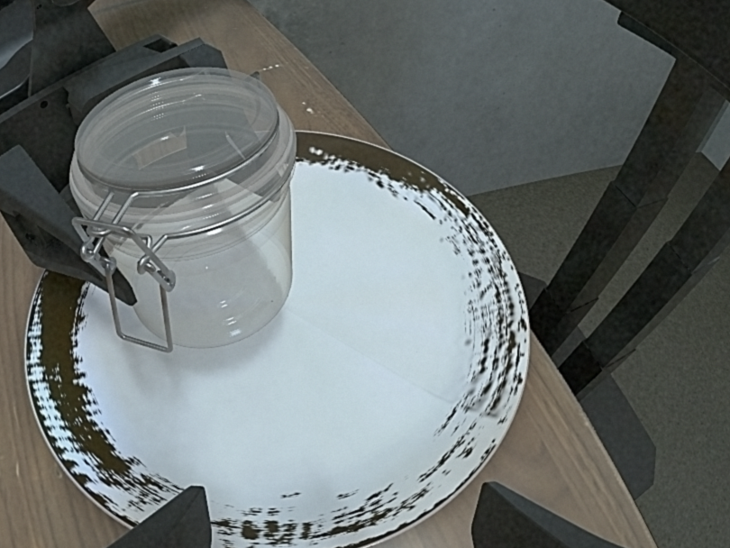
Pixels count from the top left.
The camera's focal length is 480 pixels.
gripper translation to the clear container at pixel x=199, y=269 (centimeters) ... left by 4.3, up by 3.0 and forward by 7.8
EE-frame vertical error the spot at x=50, y=291 (centimeters) ... up by 0.2
the spot at x=50, y=291 approach depth from fingertips (centimeters) ... 15.5
lateral gap from the jaws to the spot at x=50, y=291 (centimeters) ... left by 15.0
